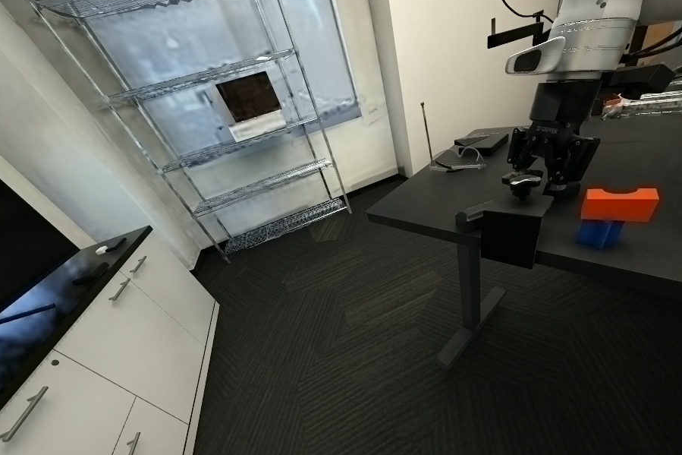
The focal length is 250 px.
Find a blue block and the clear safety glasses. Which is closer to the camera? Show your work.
Blue block: at (592, 235), depth ~ 32.5 cm
Clear safety glasses: at (444, 156), depth ~ 68.9 cm
Depths: 32.5 < 68.9
Answer: blue block
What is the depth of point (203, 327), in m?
1.52
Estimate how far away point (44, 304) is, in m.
0.92
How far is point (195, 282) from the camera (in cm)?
164.8
